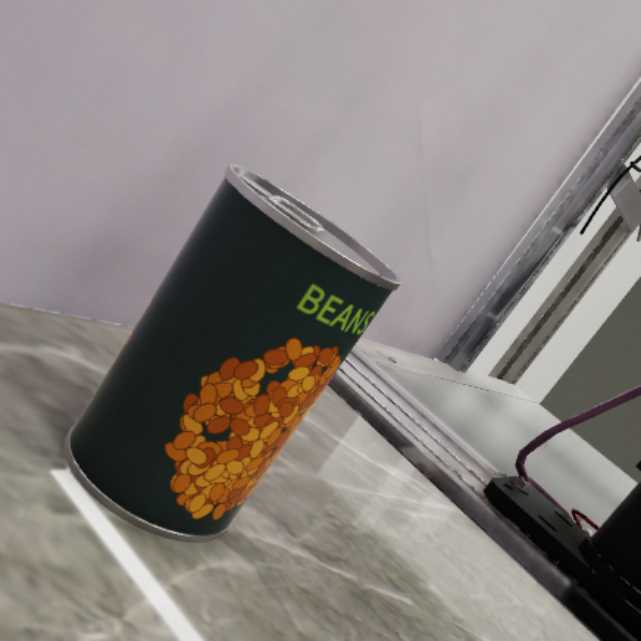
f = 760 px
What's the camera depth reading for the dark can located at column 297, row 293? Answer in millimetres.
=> 226 millimeters
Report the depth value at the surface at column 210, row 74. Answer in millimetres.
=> 435 millimeters
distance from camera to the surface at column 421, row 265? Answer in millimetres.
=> 712 millimeters
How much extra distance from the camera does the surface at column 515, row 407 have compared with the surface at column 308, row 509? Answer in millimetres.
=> 531 millimeters
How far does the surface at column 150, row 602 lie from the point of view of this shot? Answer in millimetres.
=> 215 millimeters
